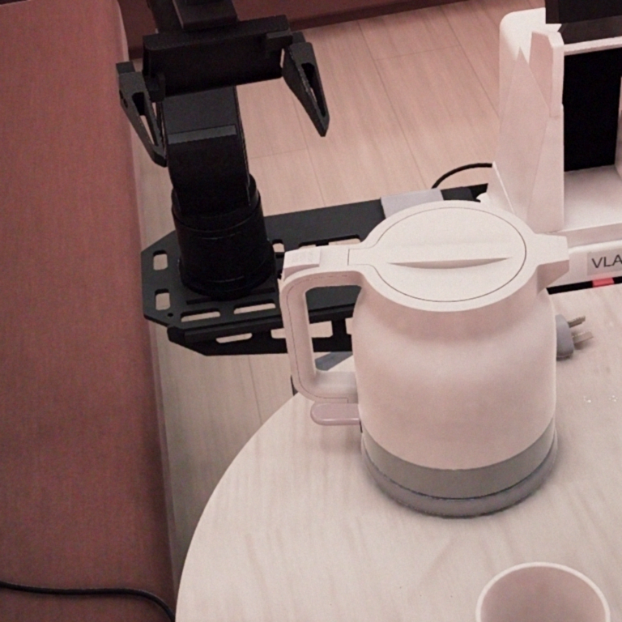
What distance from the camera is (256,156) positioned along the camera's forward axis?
8.833 feet

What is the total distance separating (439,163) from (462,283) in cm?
179.0

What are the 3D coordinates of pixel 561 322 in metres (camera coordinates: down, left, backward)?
(0.009, -0.197, -1.023)

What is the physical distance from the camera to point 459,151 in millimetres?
2629

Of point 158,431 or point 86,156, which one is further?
point 86,156

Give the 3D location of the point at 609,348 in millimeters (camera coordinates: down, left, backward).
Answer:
(30, -238, -1041)

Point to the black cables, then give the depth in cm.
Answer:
(101, 591), 129.8 cm

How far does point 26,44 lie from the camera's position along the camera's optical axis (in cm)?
221.7

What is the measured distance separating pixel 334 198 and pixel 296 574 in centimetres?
169.6

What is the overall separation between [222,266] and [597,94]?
0.36m

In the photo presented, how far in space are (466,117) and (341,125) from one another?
0.26 meters

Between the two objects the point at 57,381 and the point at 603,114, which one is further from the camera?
the point at 57,381

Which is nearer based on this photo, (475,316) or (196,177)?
(475,316)

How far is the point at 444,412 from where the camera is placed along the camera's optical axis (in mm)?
860

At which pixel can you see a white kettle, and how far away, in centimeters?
[431, 301], 82.6 centimeters

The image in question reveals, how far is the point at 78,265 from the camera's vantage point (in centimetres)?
172.6

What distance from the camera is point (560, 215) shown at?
3.686ft

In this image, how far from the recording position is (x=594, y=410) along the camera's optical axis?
3.252 ft

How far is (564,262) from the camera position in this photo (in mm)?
846
